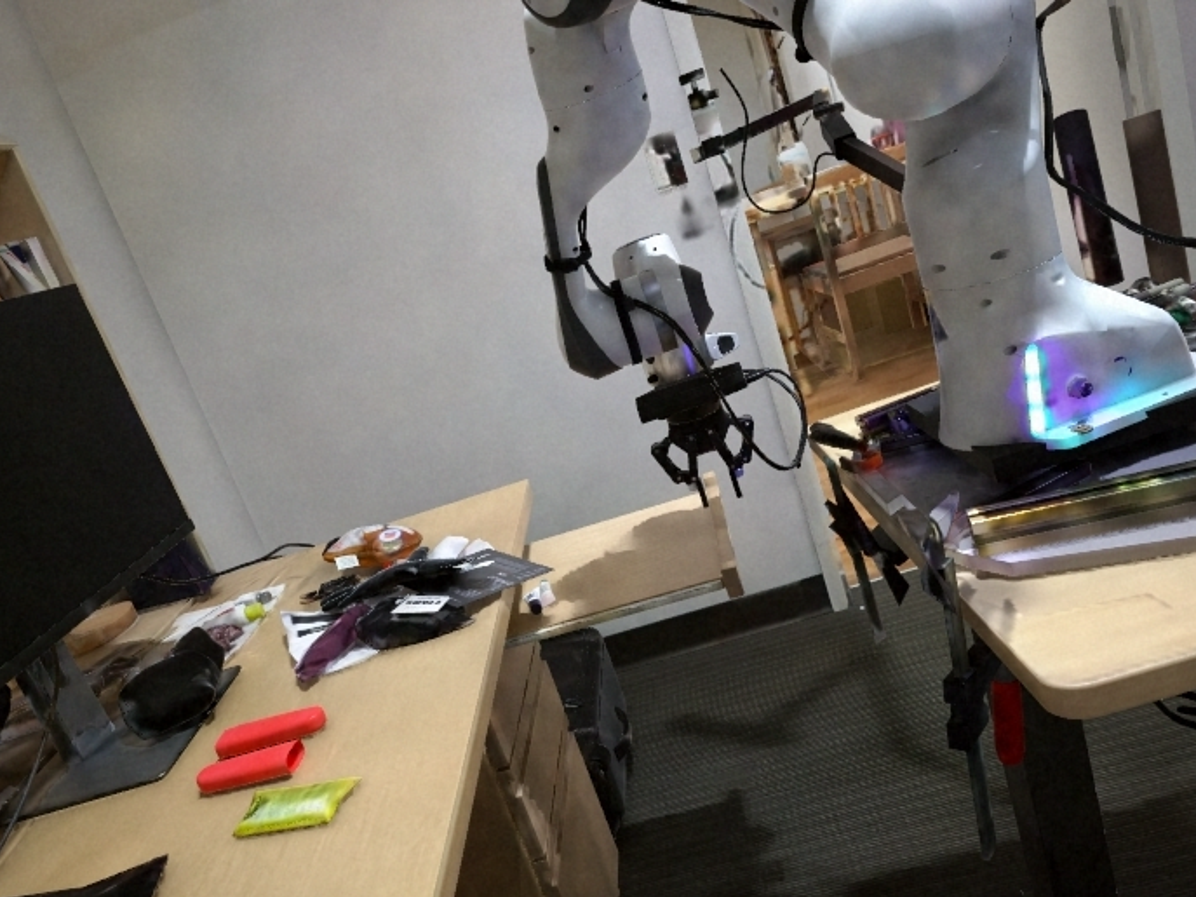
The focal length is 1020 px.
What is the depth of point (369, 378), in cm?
239.7
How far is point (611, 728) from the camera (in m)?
2.133
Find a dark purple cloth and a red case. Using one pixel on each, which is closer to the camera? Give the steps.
Dark purple cloth: pixel (312, 655), depth ≈ 118.8 cm
Red case: pixel (279, 755), depth ≈ 96.8 cm
Depths: 96.8 < 118.8
Closer: red case
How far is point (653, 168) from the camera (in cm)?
220.7
